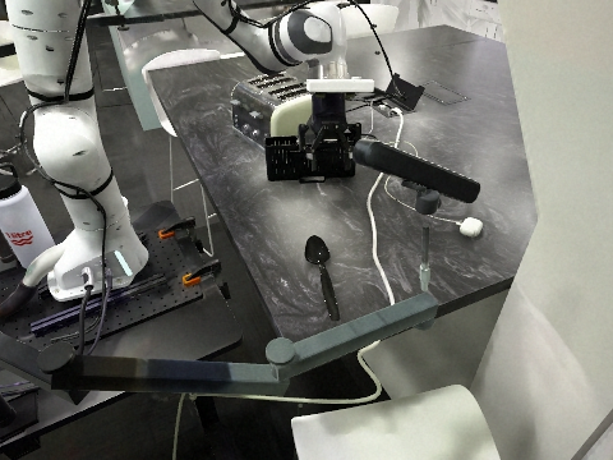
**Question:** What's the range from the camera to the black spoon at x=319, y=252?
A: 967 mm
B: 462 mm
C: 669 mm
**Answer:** A: 967 mm

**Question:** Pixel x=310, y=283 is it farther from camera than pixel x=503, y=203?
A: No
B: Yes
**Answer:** A: No

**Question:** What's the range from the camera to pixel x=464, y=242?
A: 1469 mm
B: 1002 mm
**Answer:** B: 1002 mm

